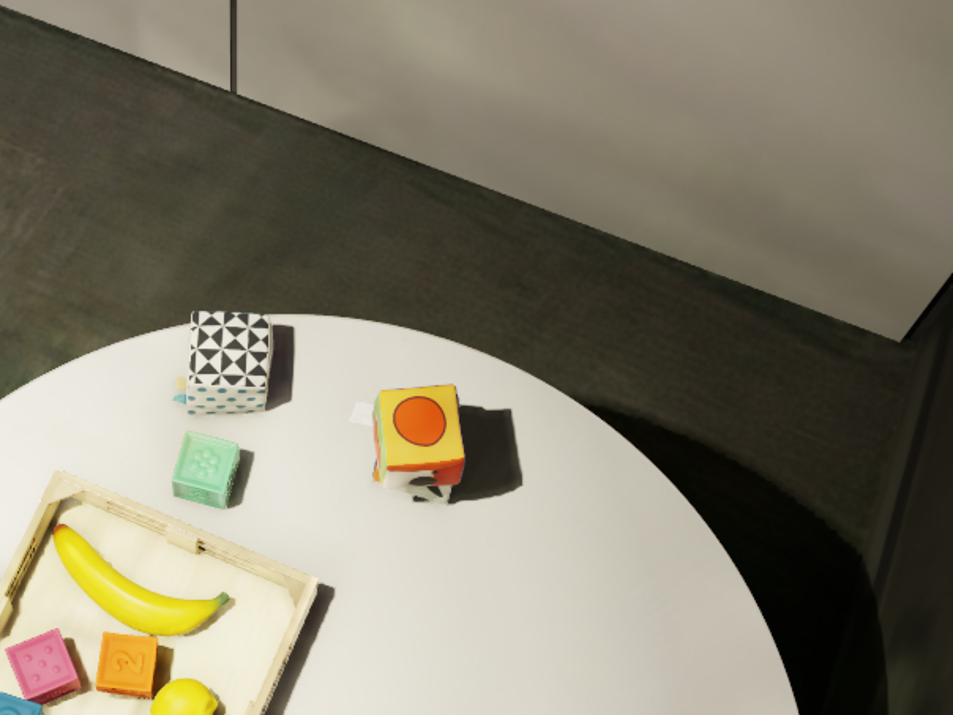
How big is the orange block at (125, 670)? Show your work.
True size: about 5.8 cm
Edge pixels: (123, 694), (130, 634)
Size in pixels = sqrt((130 - 123)^2 + (694 - 634)^2) = 60 px
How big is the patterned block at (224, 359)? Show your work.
True size: about 10.5 cm
Edge pixels: (219, 413), (229, 312)
Size in pixels = sqrt((229 - 219)^2 + (413 - 312)^2) = 101 px
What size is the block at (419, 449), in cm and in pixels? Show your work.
True size: about 9.9 cm
Edge pixels: (414, 386), (422, 485)
Size in pixels = sqrt((422 - 414)^2 + (485 - 386)^2) = 99 px
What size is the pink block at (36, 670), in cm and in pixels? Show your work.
True size: about 5.5 cm
Edge pixels: (15, 679), (70, 657)
Size in pixels = sqrt((70 - 15)^2 + (679 - 657)^2) = 59 px
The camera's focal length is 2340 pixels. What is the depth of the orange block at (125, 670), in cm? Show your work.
Depth = focal length * true size / size in pixels = 2340 * 5.8 / 60 = 226.2 cm
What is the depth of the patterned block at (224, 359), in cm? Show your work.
Depth = focal length * true size / size in pixels = 2340 * 10.5 / 101 = 243.3 cm
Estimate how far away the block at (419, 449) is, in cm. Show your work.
Depth = focal length * true size / size in pixels = 2340 * 9.9 / 99 = 234.0 cm
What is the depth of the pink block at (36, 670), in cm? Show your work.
Depth = focal length * true size / size in pixels = 2340 * 5.5 / 59 = 218.1 cm
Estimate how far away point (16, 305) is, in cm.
319.8
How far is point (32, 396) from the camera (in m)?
2.373
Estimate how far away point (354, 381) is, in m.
2.396
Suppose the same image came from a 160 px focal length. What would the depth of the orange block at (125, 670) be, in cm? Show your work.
Depth = focal length * true size / size in pixels = 160 * 5.8 / 60 = 15.5 cm
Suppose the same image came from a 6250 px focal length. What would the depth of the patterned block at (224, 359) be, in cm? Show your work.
Depth = focal length * true size / size in pixels = 6250 * 10.5 / 101 = 649.8 cm
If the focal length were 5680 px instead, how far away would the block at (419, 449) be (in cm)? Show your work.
Depth = focal length * true size / size in pixels = 5680 * 9.9 / 99 = 568.0 cm
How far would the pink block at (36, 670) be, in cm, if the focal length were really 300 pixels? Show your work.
Depth = focal length * true size / size in pixels = 300 * 5.5 / 59 = 28.0 cm
